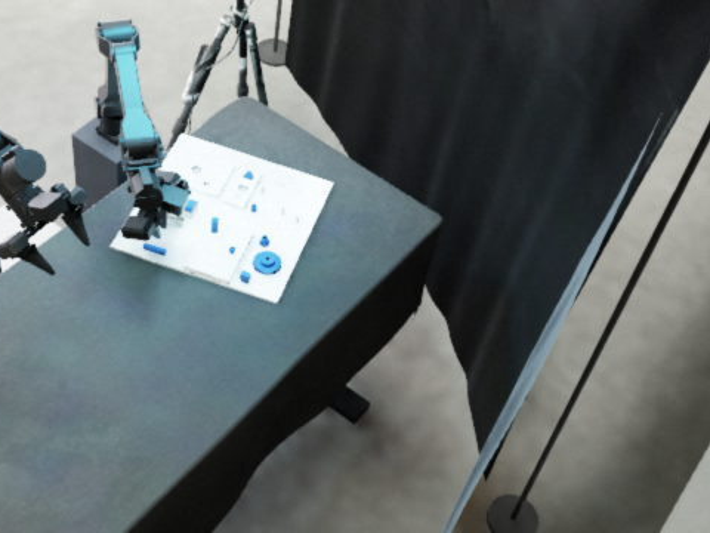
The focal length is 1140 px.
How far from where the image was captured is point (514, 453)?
3.152 m

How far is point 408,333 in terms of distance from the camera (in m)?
3.368

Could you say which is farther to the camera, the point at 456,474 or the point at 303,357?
the point at 456,474

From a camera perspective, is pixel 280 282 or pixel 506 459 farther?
pixel 506 459

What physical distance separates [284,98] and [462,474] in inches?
59.97

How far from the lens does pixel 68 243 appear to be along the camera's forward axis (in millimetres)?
2469

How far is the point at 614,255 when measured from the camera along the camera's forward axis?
367.6 cm

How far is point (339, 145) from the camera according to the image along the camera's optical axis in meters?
3.829

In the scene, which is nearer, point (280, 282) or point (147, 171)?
point (147, 171)

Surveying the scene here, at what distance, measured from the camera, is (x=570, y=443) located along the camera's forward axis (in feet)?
10.488

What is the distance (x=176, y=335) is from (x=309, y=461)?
2.740 feet

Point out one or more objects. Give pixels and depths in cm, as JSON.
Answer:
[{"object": "white task board", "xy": [225, 197], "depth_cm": 259.2}]

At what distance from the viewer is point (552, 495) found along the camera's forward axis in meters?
3.084

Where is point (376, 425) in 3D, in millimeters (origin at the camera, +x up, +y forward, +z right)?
(-440, 3152, 59)

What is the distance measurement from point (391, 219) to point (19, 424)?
0.944 meters

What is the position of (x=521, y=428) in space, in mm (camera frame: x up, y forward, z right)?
(-457, 3207, 470)

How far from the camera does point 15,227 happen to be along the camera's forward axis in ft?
10.311

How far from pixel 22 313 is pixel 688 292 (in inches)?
85.03
